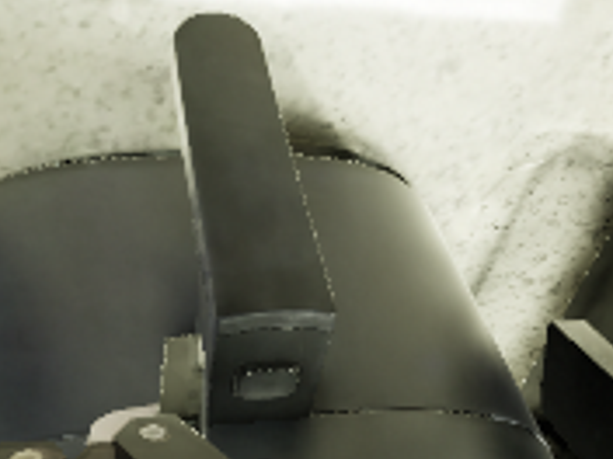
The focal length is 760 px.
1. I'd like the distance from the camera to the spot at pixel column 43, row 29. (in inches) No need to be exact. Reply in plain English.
Looking through the camera, the spot at pixel column 43, row 29 is about 12 inches away.
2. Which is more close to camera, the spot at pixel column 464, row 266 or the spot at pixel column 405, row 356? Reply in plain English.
Looking at the spot at pixel column 464, row 266 and the spot at pixel column 405, row 356, what sits nearer the lens is the spot at pixel column 405, row 356.
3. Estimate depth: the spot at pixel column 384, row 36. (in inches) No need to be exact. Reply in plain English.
Looking through the camera, the spot at pixel column 384, row 36 is about 13 inches away.
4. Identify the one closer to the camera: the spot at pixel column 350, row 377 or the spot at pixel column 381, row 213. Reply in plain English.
Between the spot at pixel column 350, row 377 and the spot at pixel column 381, row 213, the one closer to the camera is the spot at pixel column 350, row 377.
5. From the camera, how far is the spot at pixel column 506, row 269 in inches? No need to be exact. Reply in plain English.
The distance from the camera to the spot at pixel column 506, row 269 is 18 inches.
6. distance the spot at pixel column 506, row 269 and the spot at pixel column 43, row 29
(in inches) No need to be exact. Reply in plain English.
distance from the spot at pixel column 506, row 269 to the spot at pixel column 43, row 29 is roughly 11 inches
